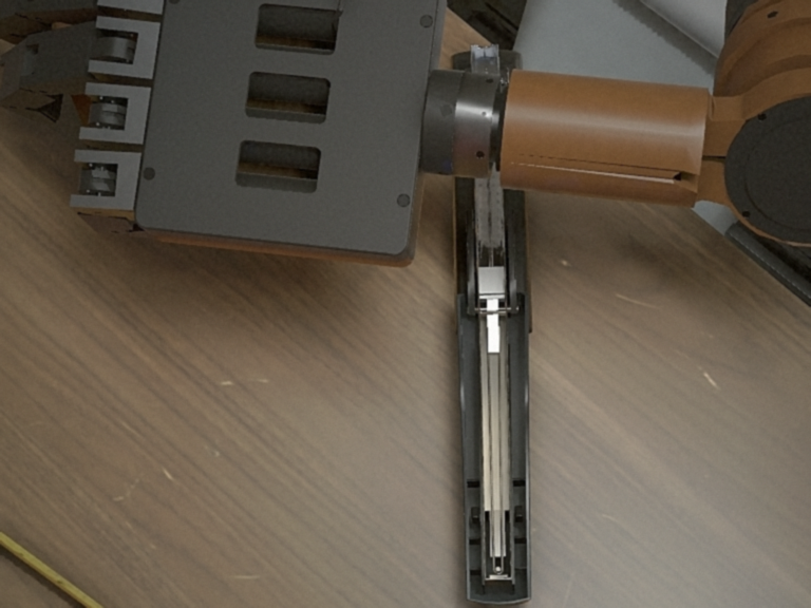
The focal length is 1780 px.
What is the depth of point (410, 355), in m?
0.88
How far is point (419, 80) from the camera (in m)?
0.75
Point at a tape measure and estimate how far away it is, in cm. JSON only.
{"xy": [7, 540], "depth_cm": 85.3}
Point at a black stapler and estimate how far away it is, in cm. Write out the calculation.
Location: (501, 356)
Edge pixels: (459, 386), (528, 383)
Apparent size = √((528 - 459)² + (386 - 383)²) = 69 px
Physical size ≈ 3.3 cm
Distance = focal length · physical size / apparent size = 1780 · 3.3 / 69 = 85.1 cm
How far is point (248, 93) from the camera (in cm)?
77.2
